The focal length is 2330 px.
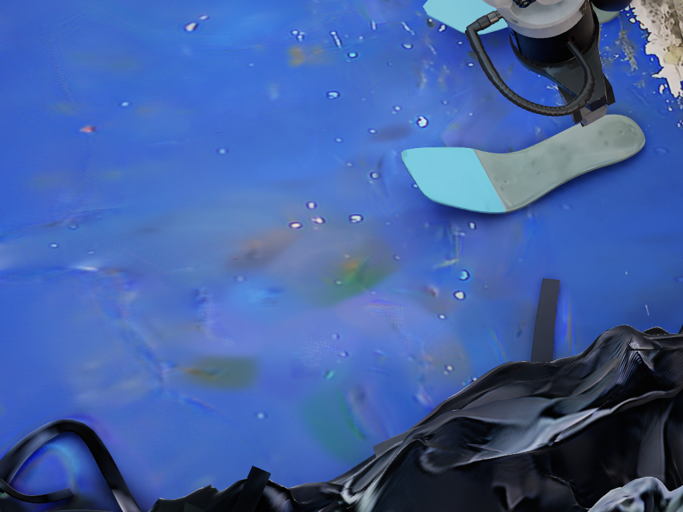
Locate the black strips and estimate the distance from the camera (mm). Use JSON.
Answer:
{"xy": [9, 463], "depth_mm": 2096}

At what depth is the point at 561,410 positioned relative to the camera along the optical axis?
2.006 m

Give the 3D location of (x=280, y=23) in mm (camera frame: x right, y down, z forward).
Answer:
(-62, -236, 2360)

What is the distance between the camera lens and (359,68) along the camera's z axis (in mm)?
2321

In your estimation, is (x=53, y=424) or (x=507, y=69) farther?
(x=507, y=69)

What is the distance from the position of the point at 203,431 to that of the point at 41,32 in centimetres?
50.4

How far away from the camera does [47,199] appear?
2.265m

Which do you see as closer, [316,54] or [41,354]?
[41,354]

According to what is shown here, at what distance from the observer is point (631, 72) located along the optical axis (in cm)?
229.3

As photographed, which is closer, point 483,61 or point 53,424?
point 483,61

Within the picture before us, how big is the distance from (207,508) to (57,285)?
1.130 feet

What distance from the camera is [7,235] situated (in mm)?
2245

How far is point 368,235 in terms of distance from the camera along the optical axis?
7.259 ft

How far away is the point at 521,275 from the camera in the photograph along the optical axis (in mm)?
2175

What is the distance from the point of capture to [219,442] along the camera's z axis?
6.901 feet

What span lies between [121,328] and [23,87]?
0.310 meters

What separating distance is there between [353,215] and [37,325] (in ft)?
1.039

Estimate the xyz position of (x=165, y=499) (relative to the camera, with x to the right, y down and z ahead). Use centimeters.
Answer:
(-15.0, 20.7, 198.1)
